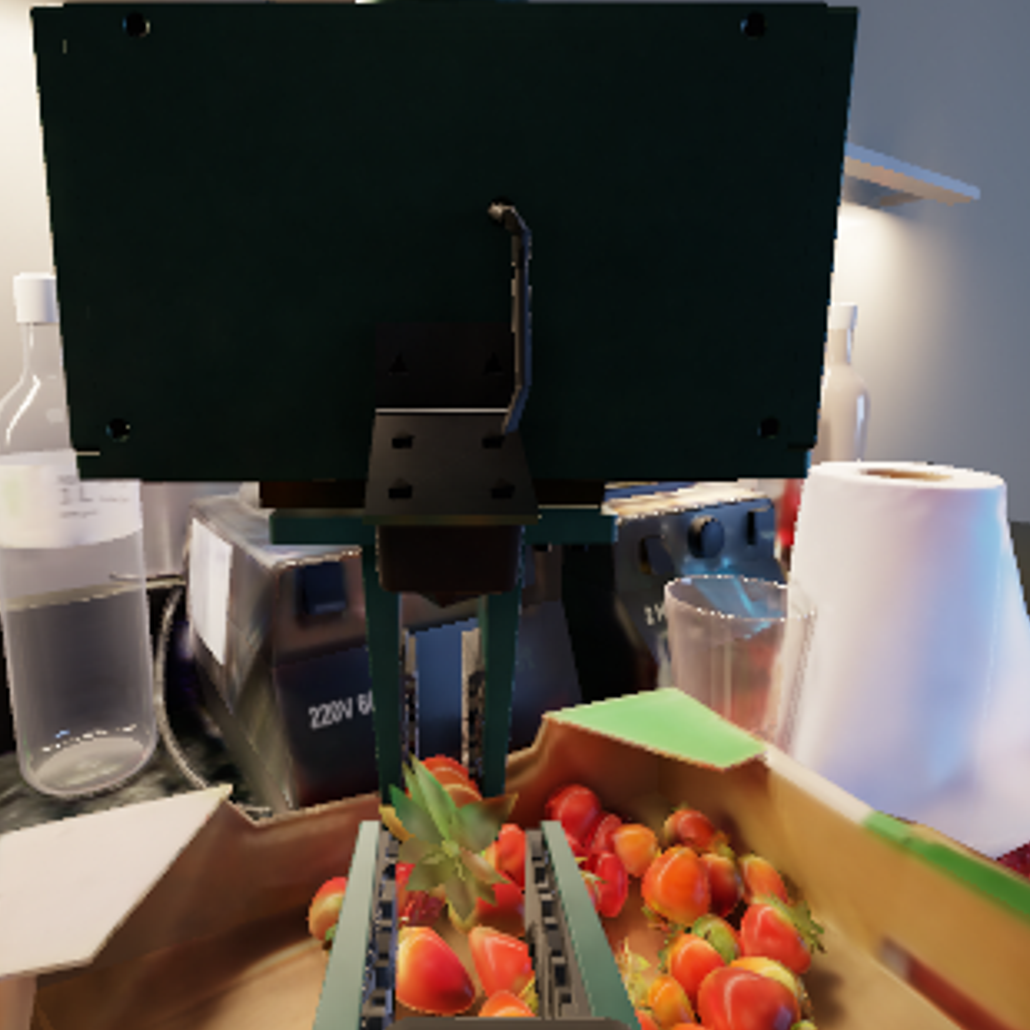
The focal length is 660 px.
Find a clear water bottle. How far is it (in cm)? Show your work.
Location: (61, 599)
Edges: (43, 322), (95, 790)
Size in pixels = sqrt((95 - 43)^2 + (790 - 322)^2) = 471 px
Real size: about 28.1 cm
Depth = focal length * real size / size in pixels = 660 * 28.1 / 471 = 39.4 cm
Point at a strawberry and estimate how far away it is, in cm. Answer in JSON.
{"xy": [699, 958], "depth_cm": 25.2}
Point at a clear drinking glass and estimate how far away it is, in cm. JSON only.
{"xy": [752, 679], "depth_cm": 34.9}
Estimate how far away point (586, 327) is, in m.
0.128
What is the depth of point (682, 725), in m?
0.336
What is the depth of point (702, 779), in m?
0.352
